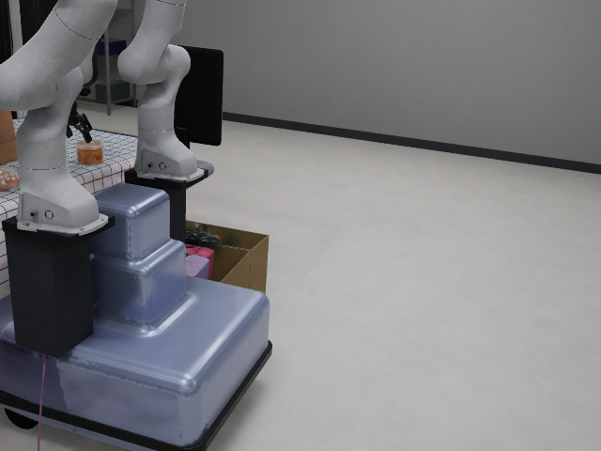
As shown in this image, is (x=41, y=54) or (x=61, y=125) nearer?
(x=41, y=54)

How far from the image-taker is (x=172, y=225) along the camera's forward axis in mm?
2063

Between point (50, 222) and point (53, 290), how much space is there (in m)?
0.177

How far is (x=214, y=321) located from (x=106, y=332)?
305 millimetres

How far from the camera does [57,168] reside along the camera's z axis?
151.9cm

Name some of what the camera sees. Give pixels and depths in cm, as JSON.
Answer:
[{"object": "orange jar", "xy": [89, 155], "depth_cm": 207.3}]

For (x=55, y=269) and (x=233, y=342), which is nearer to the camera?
(x=55, y=269)

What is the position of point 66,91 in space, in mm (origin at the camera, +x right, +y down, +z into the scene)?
(-553, -315, 1495)

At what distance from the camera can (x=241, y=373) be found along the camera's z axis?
191.5cm

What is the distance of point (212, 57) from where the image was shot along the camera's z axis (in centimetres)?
295.1

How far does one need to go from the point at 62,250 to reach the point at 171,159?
49.5 cm

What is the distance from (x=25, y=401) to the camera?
1.772 metres

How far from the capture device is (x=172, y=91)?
1.936 meters

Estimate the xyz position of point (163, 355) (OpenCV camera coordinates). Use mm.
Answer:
(-364, 346, 1688)

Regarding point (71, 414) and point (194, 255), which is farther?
point (194, 255)

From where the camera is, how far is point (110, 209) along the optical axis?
171.5 cm

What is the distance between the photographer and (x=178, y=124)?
10.227 feet

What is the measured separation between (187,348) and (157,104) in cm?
73.1
